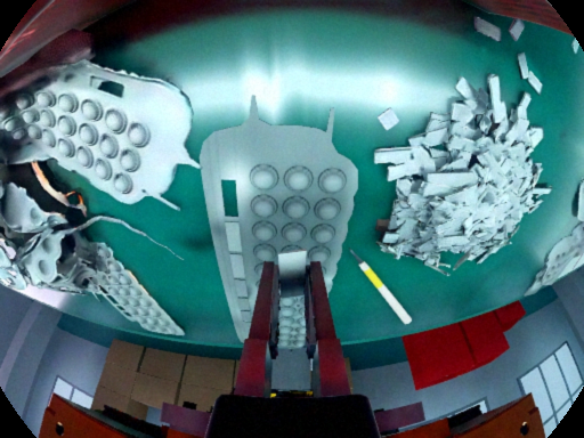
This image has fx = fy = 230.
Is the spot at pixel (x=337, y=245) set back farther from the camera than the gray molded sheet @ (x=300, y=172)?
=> yes
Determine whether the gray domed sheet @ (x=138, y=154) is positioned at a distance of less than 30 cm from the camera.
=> yes
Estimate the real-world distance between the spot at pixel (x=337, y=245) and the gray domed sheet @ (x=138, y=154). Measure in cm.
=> 17.4 cm
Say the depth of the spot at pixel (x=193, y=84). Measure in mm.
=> 117 mm
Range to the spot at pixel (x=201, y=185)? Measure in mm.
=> 159 mm
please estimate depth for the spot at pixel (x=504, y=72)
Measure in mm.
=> 97 mm
